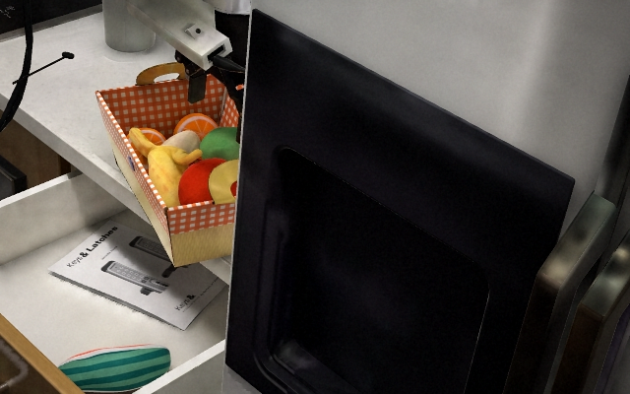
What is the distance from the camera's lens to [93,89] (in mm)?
1481

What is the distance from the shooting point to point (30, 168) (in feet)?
4.995

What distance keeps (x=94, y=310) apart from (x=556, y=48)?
34.90 inches

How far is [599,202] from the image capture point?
0.604 meters

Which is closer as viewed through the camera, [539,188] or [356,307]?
[539,188]

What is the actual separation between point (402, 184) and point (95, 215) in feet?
2.781

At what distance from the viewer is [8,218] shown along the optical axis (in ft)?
4.494

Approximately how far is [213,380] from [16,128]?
1.766 ft

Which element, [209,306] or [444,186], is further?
[209,306]

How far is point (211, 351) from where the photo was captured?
1175mm

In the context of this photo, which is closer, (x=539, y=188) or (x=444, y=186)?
(x=539, y=188)

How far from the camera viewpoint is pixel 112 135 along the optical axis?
1268 mm

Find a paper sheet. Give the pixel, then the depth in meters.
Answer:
(149, 292), 1.377 meters

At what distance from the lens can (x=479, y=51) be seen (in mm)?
640

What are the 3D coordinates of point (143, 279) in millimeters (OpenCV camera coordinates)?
(-228, 109, 1400)

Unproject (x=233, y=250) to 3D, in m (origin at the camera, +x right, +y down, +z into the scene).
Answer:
(-0.069, 0.046, 0.897)

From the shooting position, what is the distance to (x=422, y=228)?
2.377 feet

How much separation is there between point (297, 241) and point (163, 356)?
0.413m
